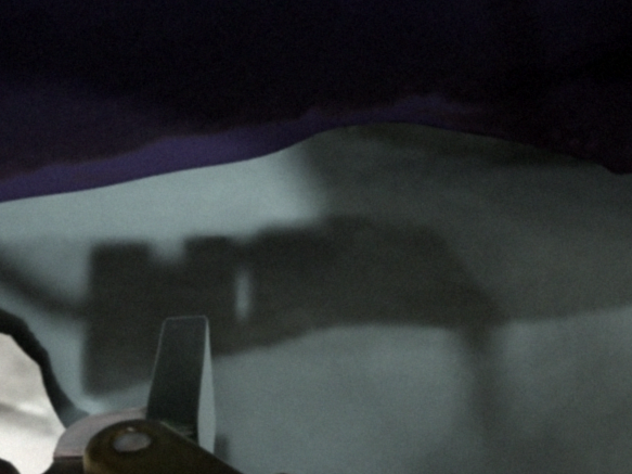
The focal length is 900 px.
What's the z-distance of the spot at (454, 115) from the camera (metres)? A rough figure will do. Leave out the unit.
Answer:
0.14
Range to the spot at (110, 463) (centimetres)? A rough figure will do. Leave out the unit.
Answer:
10
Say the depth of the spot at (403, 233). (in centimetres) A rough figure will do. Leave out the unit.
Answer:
20
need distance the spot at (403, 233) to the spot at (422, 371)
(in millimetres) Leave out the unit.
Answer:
30
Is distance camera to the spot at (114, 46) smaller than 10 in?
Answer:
yes
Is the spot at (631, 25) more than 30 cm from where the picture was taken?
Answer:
no
